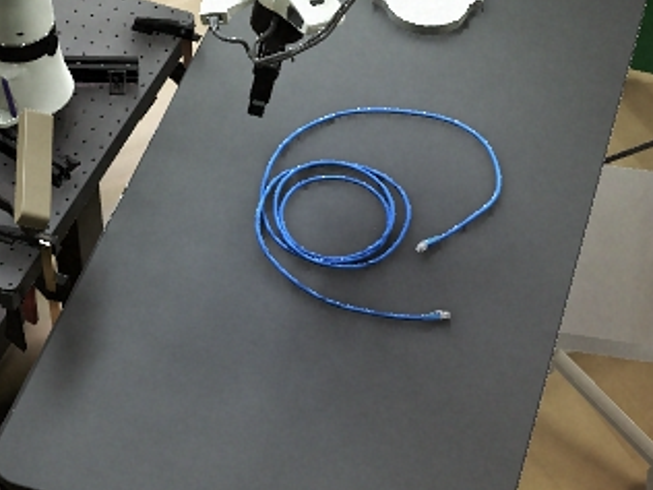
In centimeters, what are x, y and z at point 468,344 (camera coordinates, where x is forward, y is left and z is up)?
(245.7, -20.2, -14.2)

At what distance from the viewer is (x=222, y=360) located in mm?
2425

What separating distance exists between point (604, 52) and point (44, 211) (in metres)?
1.068

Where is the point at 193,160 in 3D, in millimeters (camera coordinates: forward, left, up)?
(2681, 208, 132)

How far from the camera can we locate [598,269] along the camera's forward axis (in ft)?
9.698

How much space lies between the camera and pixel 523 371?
7.966 ft

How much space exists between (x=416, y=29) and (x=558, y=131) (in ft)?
1.027

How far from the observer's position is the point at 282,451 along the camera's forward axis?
232.6cm

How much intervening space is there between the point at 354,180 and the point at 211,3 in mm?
530

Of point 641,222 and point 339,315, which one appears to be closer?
point 339,315

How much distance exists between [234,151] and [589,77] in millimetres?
605

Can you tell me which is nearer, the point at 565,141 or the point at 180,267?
the point at 180,267

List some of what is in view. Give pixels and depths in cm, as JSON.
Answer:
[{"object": "chair", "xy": [637, 290], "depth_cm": 292.8}, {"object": "blue cable", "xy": [447, 315], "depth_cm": 247.6}]

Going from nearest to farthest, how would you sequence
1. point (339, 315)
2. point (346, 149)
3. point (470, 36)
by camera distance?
point (339, 315)
point (346, 149)
point (470, 36)

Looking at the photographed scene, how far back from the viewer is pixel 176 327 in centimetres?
246.1

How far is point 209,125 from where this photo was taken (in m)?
2.733

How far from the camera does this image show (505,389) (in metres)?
2.406

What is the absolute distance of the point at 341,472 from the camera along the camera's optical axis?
7.568 feet
